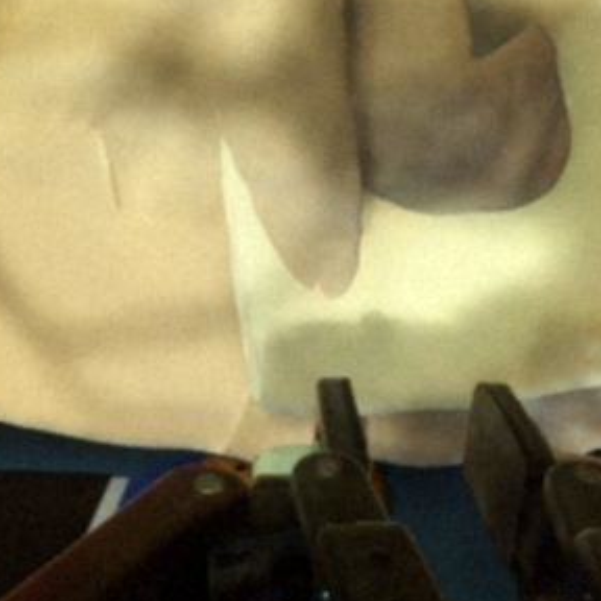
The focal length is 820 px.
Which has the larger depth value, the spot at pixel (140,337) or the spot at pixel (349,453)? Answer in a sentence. Between the spot at pixel (140,337) and the spot at pixel (349,453), the more distant from the lens is the spot at pixel (140,337).
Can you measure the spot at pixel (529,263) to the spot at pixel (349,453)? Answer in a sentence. The spot at pixel (529,263) and the spot at pixel (349,453) are 103 mm apart.
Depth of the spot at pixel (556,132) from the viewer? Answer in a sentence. From the lens, the spot at pixel (556,132) is about 210 mm away.
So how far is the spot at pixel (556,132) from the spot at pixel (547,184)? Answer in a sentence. distance from the spot at pixel (556,132) to the spot at pixel (547,184) is roughly 13 mm
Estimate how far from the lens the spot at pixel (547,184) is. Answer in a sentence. The spot at pixel (547,184) sits 214 mm from the camera.
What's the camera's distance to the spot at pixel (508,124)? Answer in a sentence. Relative to the camera, the spot at pixel (508,124) sits at a depth of 202 mm.
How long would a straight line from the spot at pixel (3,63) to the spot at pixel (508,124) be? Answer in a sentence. From the spot at pixel (3,63) to the spot at pixel (508,124) it is 127 mm.
